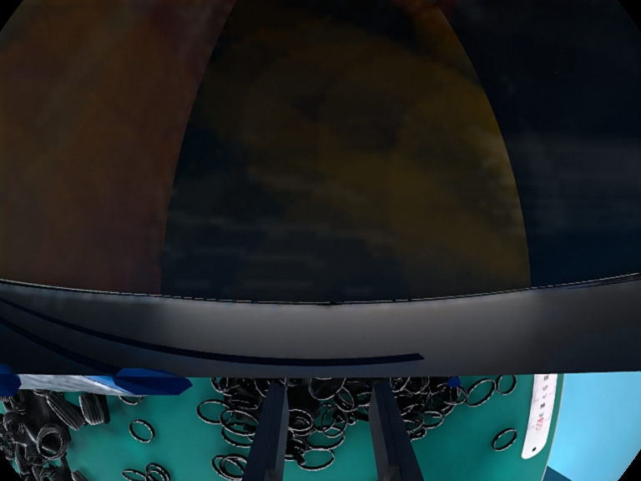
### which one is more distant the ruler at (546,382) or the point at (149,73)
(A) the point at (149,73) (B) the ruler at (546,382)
(B) the ruler at (546,382)

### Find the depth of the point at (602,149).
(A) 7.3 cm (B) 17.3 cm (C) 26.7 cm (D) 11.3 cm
(A) 7.3 cm

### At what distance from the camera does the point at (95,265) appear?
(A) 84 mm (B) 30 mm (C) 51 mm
(A) 84 mm

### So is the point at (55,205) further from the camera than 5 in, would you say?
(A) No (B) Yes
(A) No

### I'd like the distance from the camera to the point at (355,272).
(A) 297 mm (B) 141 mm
(B) 141 mm

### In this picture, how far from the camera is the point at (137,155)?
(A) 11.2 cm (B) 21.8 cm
(A) 11.2 cm

